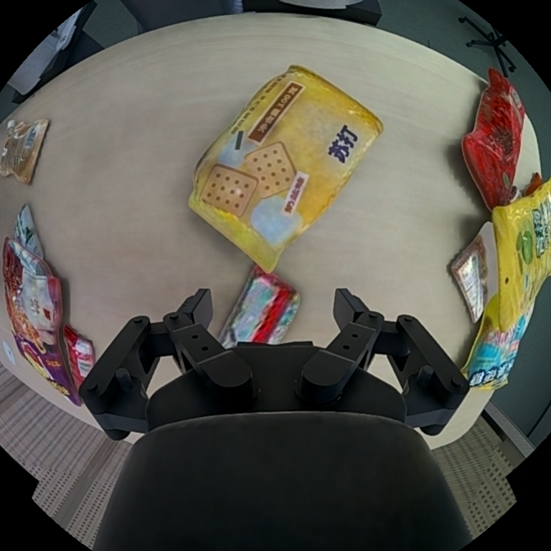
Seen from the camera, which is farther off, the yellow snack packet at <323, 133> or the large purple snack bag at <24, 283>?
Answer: the large purple snack bag
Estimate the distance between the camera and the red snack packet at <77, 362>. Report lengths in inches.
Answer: 9.4 in
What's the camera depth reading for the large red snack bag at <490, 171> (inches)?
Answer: 6.0 in
